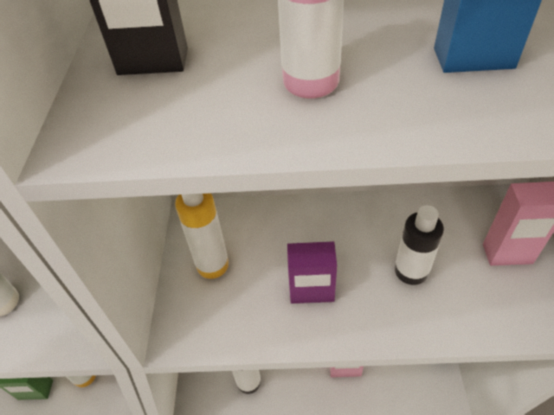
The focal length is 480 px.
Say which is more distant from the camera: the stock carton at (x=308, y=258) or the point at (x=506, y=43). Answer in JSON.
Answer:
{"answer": "stock carton at (x=308, y=258)"}
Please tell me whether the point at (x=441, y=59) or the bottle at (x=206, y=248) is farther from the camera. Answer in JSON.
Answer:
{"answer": "bottle at (x=206, y=248)"}
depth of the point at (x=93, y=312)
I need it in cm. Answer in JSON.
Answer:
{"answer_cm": 52.5}
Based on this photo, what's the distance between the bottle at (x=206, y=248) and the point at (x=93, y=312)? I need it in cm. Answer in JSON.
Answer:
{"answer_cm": 18.4}
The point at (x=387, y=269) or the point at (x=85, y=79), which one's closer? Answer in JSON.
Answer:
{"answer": "point at (x=85, y=79)"}
